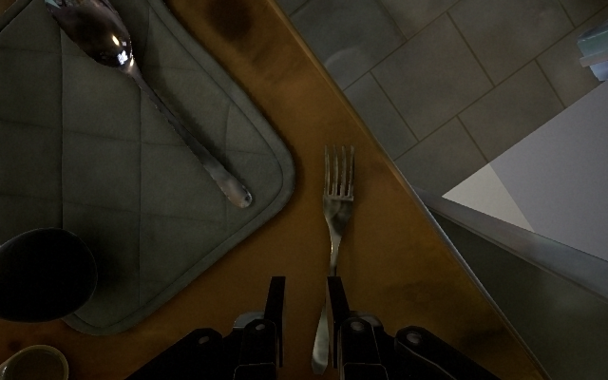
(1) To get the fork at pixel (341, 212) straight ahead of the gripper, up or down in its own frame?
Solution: Up.
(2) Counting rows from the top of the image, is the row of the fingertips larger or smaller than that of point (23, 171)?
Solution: Larger.
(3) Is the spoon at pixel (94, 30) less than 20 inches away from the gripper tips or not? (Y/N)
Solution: Y.
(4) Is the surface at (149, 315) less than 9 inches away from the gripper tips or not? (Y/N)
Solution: Y.
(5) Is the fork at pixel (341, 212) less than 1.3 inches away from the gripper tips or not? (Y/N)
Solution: N.
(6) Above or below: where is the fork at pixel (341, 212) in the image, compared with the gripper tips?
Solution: Above.
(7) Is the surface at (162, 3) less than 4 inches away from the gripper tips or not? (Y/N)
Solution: N.
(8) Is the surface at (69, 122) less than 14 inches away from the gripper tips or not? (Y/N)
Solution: Y.
